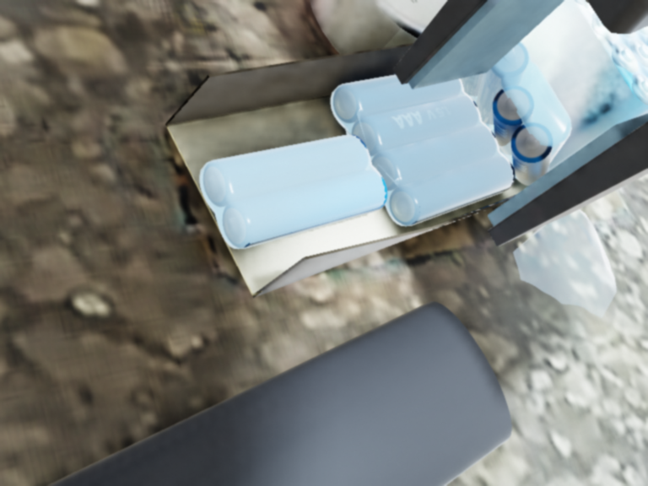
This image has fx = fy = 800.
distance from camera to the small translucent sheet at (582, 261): 22.6 cm
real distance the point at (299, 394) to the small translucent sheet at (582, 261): 10.4 cm
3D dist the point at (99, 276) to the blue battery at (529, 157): 10.8 cm
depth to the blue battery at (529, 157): 20.0 cm
